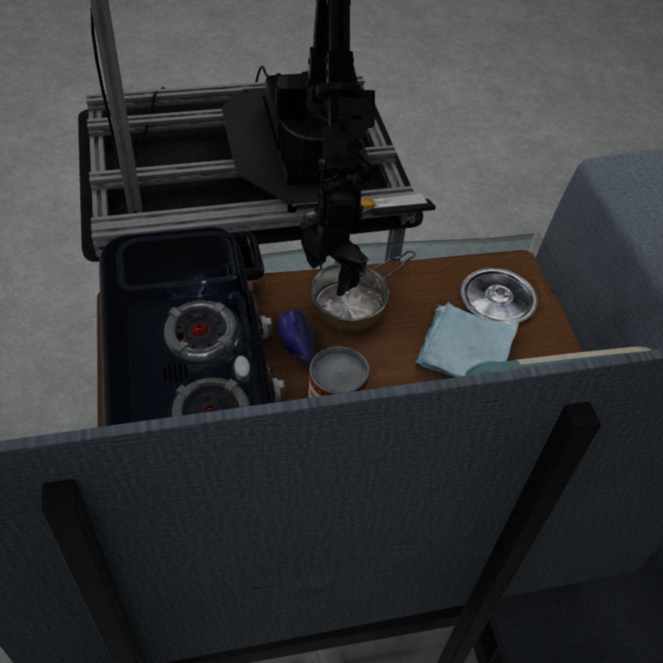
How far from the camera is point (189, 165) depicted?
1162mm

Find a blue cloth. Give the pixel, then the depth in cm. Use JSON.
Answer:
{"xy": [460, 332], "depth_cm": 96.3}

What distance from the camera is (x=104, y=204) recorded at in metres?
1.126

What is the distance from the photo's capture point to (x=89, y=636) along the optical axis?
72.3 centimetres

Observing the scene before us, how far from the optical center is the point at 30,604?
0.647 m

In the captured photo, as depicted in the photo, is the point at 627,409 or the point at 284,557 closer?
the point at 627,409

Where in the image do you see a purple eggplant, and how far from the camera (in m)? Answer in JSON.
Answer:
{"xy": [293, 338], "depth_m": 0.913}

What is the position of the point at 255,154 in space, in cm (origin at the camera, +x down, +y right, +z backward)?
(-26.0, -11.3, -115.5)

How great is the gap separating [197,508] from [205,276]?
46.4cm

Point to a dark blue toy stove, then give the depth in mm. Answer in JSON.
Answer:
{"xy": [159, 314], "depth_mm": 915}

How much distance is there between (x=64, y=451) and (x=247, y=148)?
0.758 meters

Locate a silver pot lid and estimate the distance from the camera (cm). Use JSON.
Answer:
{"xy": [490, 295], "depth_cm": 101.7}

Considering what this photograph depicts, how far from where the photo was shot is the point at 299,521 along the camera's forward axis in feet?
2.082

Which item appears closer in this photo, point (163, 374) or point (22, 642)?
point (22, 642)

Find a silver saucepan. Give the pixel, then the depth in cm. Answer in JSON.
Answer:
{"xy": [359, 303], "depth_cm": 99.8}

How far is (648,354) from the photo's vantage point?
560mm

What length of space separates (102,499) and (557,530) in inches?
17.53

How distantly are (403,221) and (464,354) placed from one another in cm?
29.5

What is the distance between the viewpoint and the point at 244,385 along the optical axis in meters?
0.856

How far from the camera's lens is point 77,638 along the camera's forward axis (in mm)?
720

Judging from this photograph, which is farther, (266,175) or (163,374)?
(266,175)

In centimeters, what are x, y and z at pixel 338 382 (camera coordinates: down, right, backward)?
(5.5, 0.8, -85.5)
